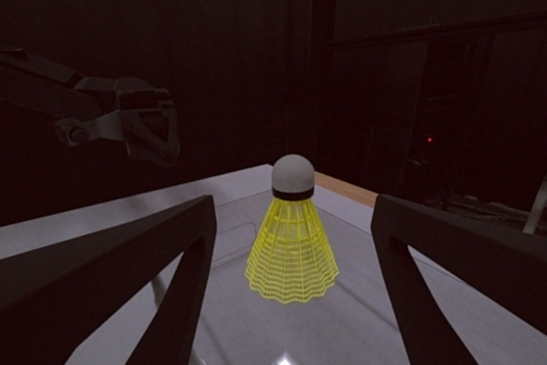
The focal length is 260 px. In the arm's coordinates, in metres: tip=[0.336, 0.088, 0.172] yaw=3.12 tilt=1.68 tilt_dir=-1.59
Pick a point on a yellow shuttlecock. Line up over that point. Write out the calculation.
Yellow shuttlecock: at (287, 173)
Going straight down, the gripper lands at: (292, 359)
Offset right in the image ≈ -0.002 m
Offset up in the image ≈ 0.052 m
Image right, in the arm's axes = (cos(yaw), sin(yaw)) = (cos(3.12), sin(3.12)) = (-1.000, 0.022)
Image up, in the arm's axes = (-sin(yaw), cos(yaw)) = (-0.022, -1.000)
Move = offset right × image right + offset up × image up = -0.002 × (-1.000, 0.022) + 0.052 × (-0.022, -1.000) = (0.001, -0.052) m
Target = tip + move = (0.336, 0.088) + (0.001, -0.052) = (0.337, 0.036) m
Distance to move = √(0.001² + (-0.052)²) = 0.052 m
Lined up before the move (within 0.02 m)? 0.052 ≥ 0.02, so no
